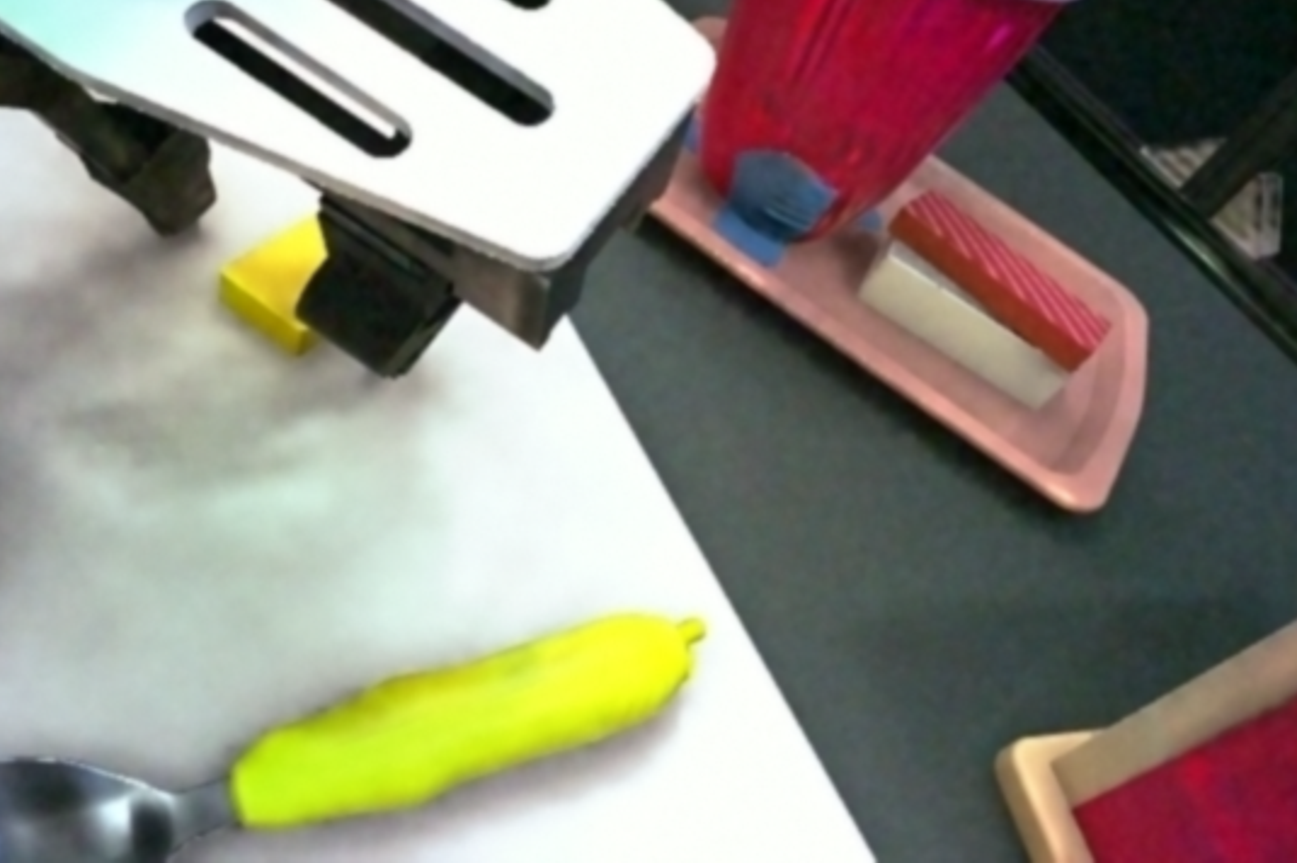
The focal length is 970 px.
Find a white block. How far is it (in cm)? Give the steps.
Pixel: (968, 321)
Edges: (872, 264), (1052, 394)
Size in pixels = sqrt((1052 - 872)^2 + (394 - 264)^2) = 222 px
True size: about 7.3 cm
Depth = focal length * true size / size in pixels = 970 * 7.3 / 222 = 31.9 cm
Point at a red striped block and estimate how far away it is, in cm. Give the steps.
Pixel: (958, 246)
Edges: (904, 204), (1093, 351)
Size in pixels = sqrt((1093 - 904)^2 + (351 - 204)^2) = 239 px
True size: about 7.5 cm
Depth = focal length * true size / size in pixels = 970 * 7.5 / 239 = 30.4 cm
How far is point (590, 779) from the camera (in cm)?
18.7
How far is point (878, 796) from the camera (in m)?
0.214
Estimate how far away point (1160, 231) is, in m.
0.468
